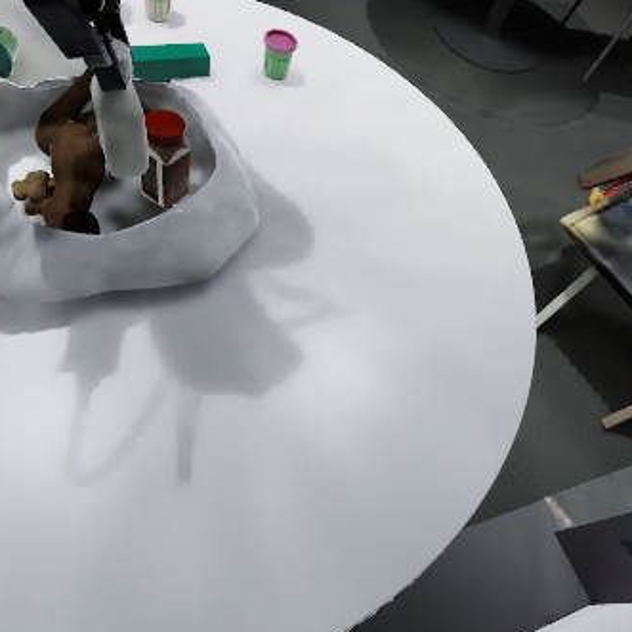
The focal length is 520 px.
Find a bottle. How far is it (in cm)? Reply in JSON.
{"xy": [119, 134], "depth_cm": 45.7}
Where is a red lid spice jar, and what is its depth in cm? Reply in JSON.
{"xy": [174, 168], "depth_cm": 57.9}
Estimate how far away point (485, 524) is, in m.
1.267
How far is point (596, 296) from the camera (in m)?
1.765
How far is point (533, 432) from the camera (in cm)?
144.2
